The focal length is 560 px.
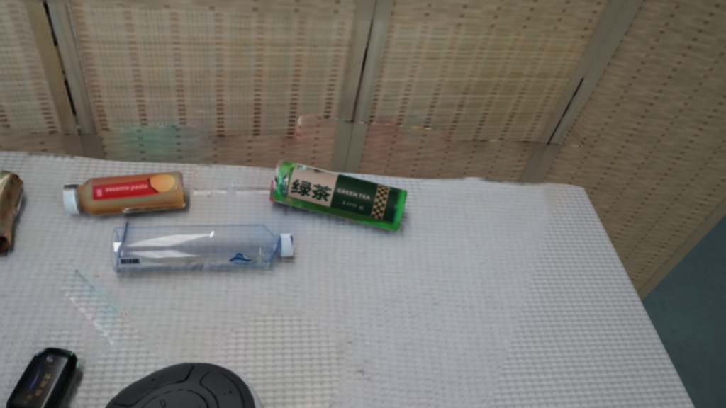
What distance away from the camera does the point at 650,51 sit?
106.5cm

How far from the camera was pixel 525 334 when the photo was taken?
30.56 inches

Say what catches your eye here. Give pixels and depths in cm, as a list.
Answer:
- brown bottle (101, 203): 75.8 cm
- green can (364, 210): 81.7 cm
- black bottle (39, 386): 59.1 cm
- clear plastic bottle (127, 242): 70.2 cm

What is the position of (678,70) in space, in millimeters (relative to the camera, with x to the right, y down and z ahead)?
(617, -261, 1088)

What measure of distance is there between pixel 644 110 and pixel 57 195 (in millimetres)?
1104

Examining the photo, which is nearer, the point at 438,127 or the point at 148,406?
the point at 148,406

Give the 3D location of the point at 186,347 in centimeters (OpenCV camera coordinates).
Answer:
(-21.6, 17.6, 68.3)

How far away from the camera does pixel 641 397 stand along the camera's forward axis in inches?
29.19

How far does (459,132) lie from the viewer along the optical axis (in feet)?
3.819

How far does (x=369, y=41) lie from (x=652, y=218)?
0.898m

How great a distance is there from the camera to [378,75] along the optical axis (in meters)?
1.000

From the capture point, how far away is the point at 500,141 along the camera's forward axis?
1214 millimetres

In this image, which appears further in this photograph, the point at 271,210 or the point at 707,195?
the point at 707,195

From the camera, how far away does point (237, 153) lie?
1.068 m

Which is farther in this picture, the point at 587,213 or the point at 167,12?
the point at 587,213

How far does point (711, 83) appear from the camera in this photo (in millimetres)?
1101

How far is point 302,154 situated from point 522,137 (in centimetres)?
48.4

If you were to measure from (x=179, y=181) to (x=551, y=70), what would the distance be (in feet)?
2.406
